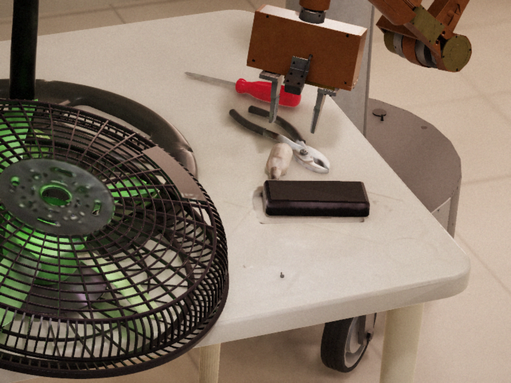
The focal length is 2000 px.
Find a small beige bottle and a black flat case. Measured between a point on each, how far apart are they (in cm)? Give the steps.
Small beige bottle: at (283, 159), depth: about 289.7 cm
Black flat case: at (313, 199), depth: about 280.8 cm
Offset in the image plane: about 7.2 cm
Depth offset = 289.7 - 280.8 = 8.9 cm
Straight-line distance = sqrt(offset in the image plane^2 + depth offset^2) = sqrt(7.2^2 + 8.9^2) = 11.4 cm
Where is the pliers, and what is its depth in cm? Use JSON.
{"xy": [307, 157], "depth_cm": 294.6}
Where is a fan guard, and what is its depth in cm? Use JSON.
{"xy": [68, 370], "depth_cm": 241.8}
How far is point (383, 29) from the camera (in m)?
3.069
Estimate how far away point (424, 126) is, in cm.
393.8
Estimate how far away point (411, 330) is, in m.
2.798
